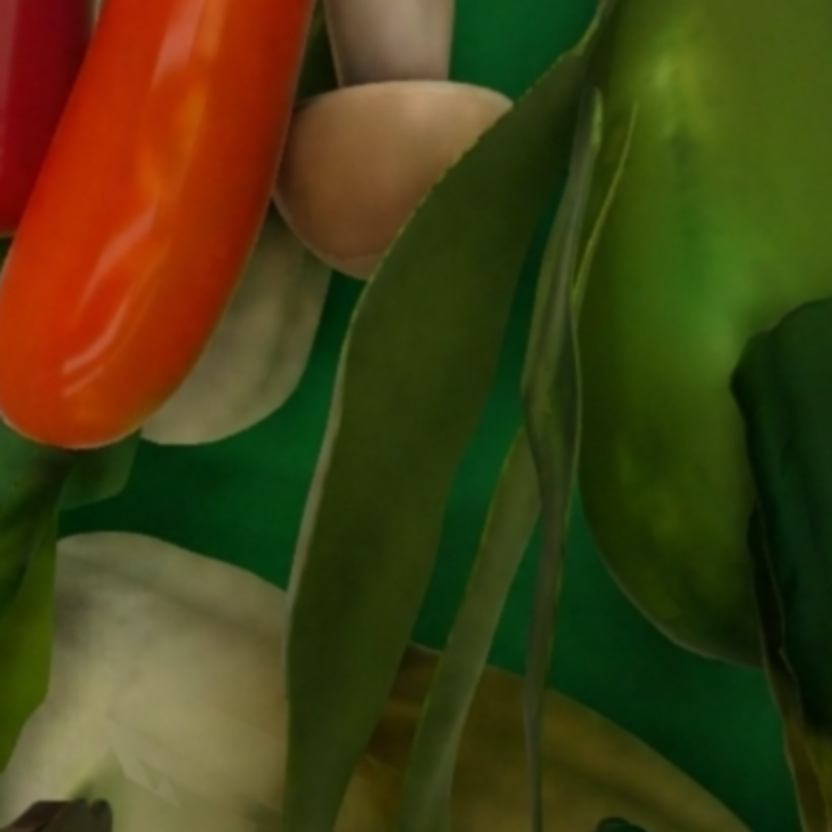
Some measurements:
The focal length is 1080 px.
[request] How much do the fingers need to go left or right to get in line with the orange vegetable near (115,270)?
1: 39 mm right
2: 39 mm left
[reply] 2
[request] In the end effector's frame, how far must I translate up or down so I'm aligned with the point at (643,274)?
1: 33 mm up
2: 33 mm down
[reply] 1
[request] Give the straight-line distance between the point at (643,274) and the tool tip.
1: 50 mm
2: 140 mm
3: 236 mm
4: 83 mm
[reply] 4
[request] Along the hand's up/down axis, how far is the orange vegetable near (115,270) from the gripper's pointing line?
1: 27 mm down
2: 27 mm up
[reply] 2
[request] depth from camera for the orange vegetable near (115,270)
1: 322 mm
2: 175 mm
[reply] 2
